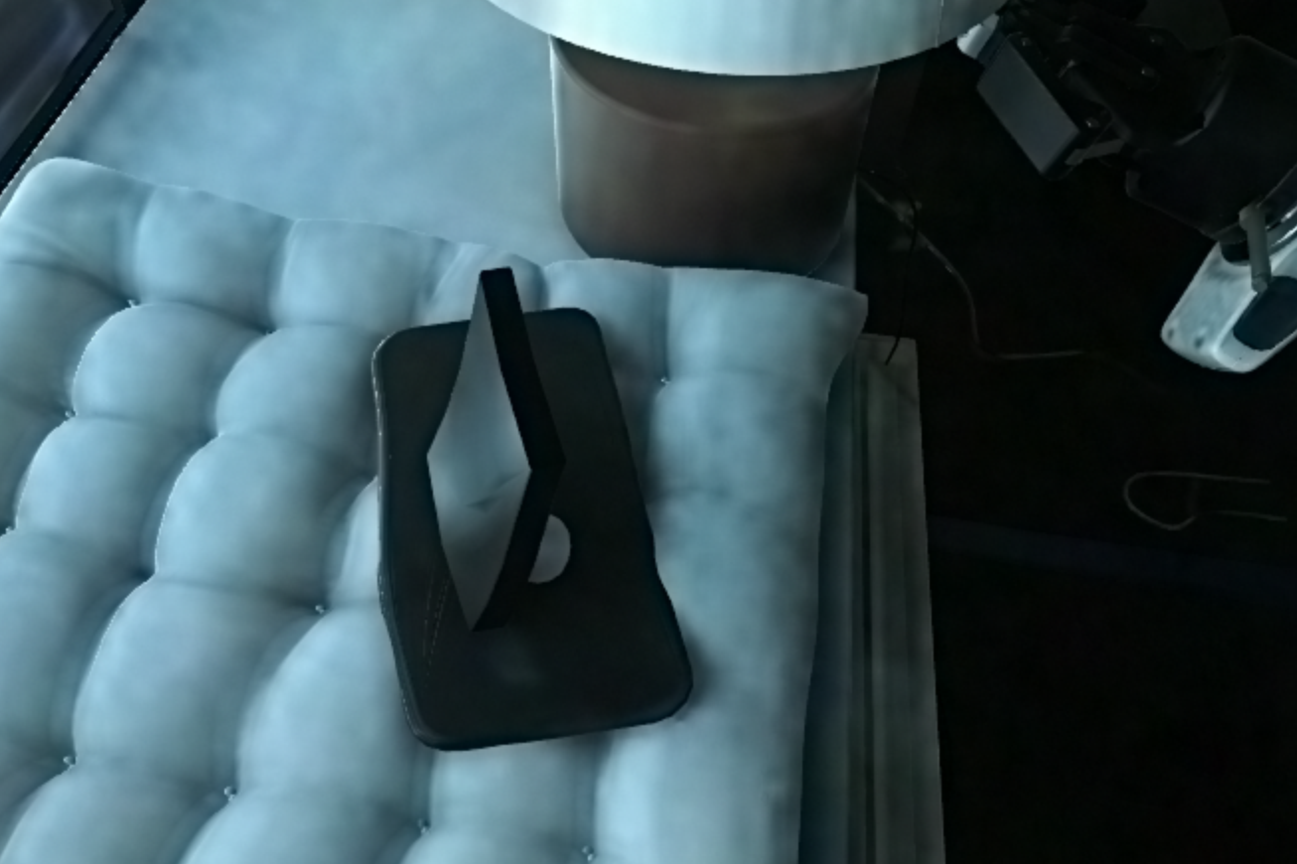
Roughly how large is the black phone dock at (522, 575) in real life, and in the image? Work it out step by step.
Real span ≈ 14.8 cm
Opposite edges: (467, 319), (558, 738)
Apparent span = √((558 − 467)² + (738 − 319)²) = 429 px
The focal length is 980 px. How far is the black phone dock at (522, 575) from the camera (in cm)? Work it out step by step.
Depth = focal length × real span / apparent span = 980 × 14.8 / 429 = 33.8 cm
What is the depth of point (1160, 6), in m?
1.551
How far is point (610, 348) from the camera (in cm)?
44.5
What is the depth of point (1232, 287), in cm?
42.6
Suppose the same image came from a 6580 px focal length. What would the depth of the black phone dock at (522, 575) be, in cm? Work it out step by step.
Depth = focal length × real span / apparent span = 6580 × 14.8 / 429 = 227.0 cm
